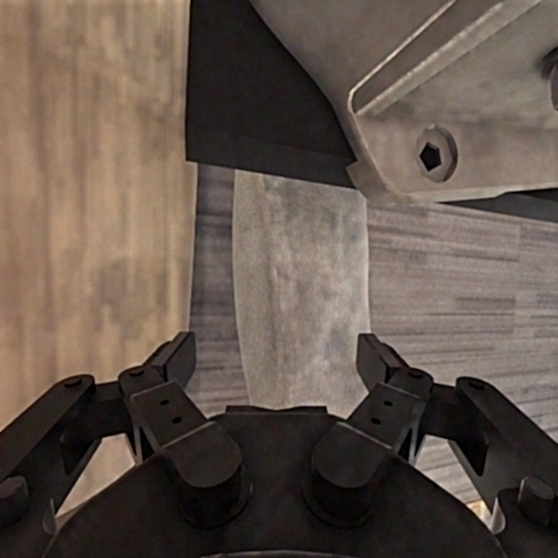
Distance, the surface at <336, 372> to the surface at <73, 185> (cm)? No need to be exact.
18 cm.
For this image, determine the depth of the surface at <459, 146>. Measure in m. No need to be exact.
0.08 m.
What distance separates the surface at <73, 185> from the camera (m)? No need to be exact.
0.12 m.
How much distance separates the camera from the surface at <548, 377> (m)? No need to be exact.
0.82 m.
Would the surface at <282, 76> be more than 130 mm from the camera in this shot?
No.
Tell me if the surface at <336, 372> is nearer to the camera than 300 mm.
Yes.
